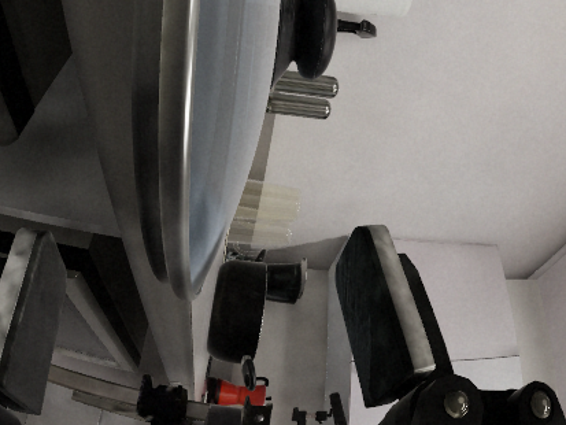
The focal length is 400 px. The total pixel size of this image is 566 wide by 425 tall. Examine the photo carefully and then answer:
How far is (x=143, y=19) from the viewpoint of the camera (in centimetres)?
6.5

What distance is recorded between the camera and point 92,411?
0.865 meters

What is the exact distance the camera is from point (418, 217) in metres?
1.574

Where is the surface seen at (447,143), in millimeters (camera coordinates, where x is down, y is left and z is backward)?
(-204, -545, -1246)

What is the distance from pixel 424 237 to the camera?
1.696 m

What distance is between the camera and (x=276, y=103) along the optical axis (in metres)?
0.924

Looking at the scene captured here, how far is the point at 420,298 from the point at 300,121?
113.8 cm

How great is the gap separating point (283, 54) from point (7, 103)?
0.192 meters

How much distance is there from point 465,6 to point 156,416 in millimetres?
1041

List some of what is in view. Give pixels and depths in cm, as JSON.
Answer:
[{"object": "black pot", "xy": [243, 285], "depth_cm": 83.3}, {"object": "glass lid", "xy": [198, 110], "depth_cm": 7.5}]

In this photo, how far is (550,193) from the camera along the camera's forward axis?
1459 mm

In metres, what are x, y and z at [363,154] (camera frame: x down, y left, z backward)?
(-0.181, -0.265, -1.293)

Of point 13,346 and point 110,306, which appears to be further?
point 110,306

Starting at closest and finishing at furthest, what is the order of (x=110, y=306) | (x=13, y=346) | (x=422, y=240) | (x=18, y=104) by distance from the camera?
(x=13, y=346)
(x=18, y=104)
(x=110, y=306)
(x=422, y=240)

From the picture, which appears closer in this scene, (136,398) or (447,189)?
(136,398)

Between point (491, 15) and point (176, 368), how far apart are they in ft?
3.424

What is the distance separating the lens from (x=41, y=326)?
0.231ft

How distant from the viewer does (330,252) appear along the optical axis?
5.904 feet
